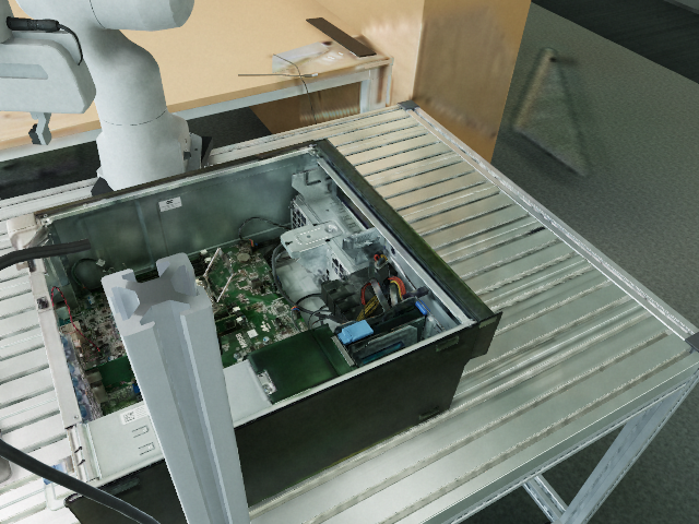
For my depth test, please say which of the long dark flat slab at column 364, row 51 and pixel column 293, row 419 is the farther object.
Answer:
The long dark flat slab at column 364, row 51 is deeper.
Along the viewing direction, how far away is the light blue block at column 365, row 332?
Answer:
63.3 cm or so.
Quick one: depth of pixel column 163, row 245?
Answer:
Close to 87.4 cm.
